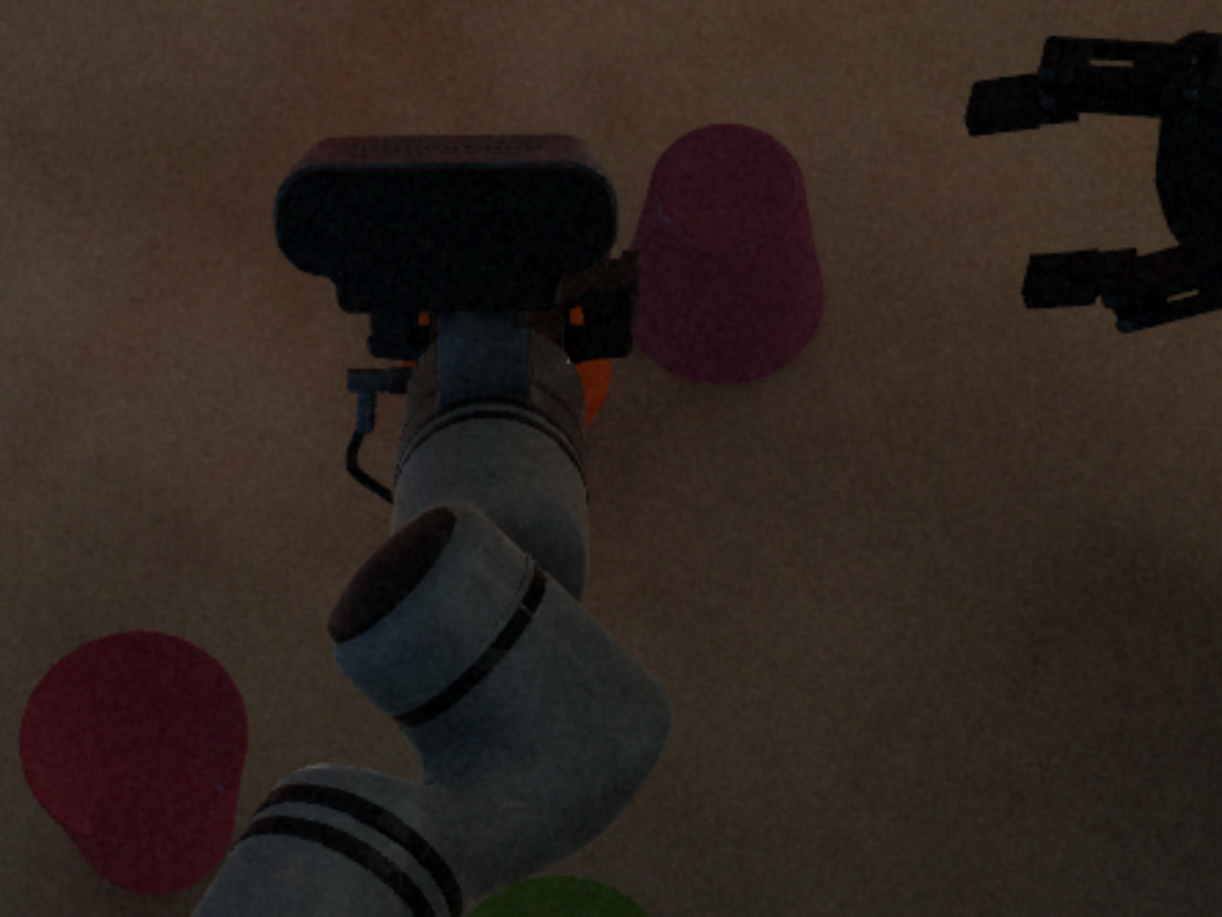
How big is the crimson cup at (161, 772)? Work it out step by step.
Real size ≈ 8.9 cm
Edge pixels: (64, 655), (225, 848)
Size in the image = √((225 - 64)² + (848 - 655)²) = 251 px
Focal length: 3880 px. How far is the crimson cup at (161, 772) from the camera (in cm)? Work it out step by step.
Depth = focal length · real size / size in the image = 3880 · 8.9 / 251 = 137.6 cm
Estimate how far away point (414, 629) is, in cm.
100.5
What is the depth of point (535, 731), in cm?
100.9
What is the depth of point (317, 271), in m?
1.129
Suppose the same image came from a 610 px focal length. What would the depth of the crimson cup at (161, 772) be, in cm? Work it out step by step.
Depth = focal length · real size / size in the image = 610 · 8.9 / 251 = 21.6 cm
